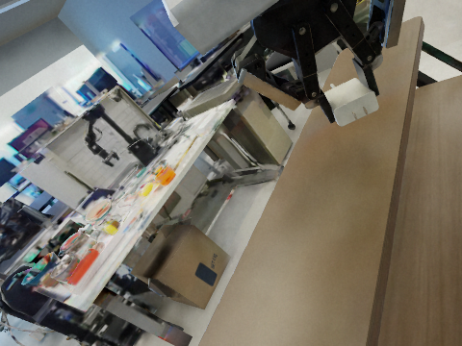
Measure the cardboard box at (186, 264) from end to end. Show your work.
True size ≈ 42.8 cm
Edge pixels: (153, 241), (216, 285)
Size in pixels = sqrt((216 - 153)^2 + (285 - 241)^2) = 77 px
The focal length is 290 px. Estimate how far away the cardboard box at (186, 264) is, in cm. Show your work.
Distance = focal length * true size / size in pixels = 290 * 42.8 / 77 = 161.2 cm
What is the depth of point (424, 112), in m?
0.494
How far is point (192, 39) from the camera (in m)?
0.107
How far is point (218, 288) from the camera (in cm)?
153.4
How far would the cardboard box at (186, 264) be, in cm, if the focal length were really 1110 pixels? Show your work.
Distance = focal length * true size / size in pixels = 1110 * 42.8 / 77 = 617.0 cm
